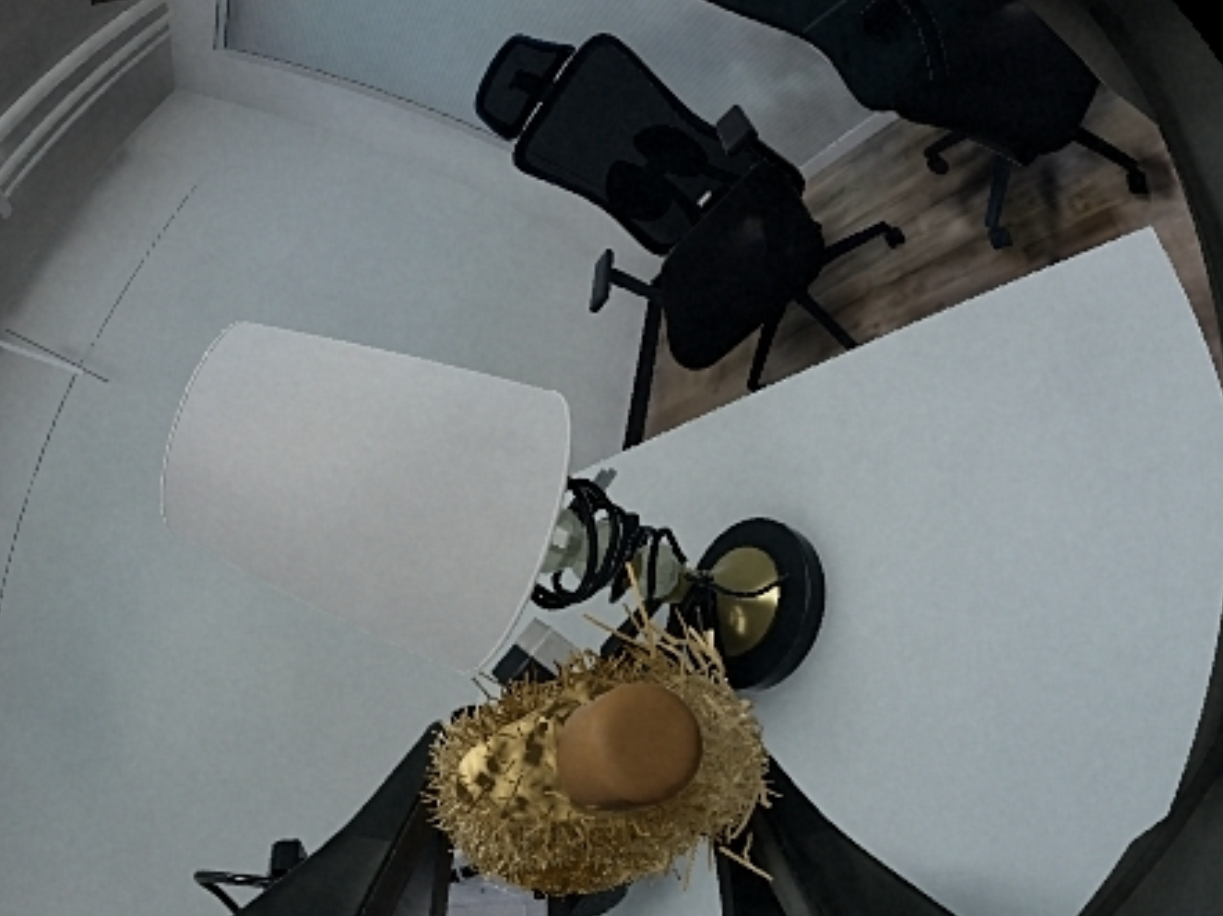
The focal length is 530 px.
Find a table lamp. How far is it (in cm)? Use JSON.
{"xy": [314, 507], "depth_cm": 19.6}
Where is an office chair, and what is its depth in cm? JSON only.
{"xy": [950, 76], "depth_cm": 66.3}
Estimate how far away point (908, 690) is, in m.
0.253
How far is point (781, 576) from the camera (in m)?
0.341
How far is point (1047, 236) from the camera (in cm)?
80.1
